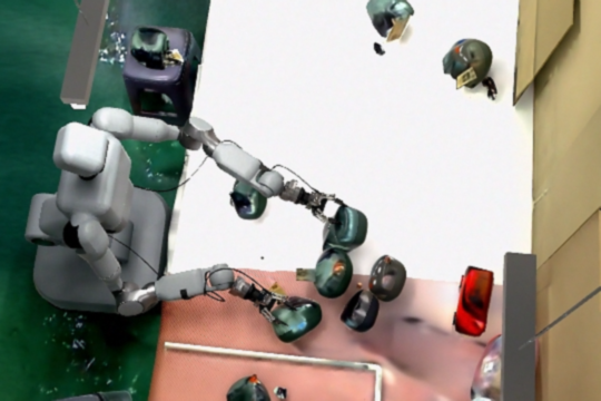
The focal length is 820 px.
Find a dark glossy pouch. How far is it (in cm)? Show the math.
Pixel: (149, 43)
Edge pixels: (137, 29), (165, 67)
Span in pixels = √((165 − 137)² + (67 − 29)²) = 47 px
Physical span ≈ 21.5 cm
Distance from the camera = focal length × physical span / span in pixels = 820 × 21.5 / 47 = 375.1 cm
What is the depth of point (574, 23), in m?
2.875
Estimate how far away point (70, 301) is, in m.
3.688
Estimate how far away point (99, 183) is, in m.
2.841
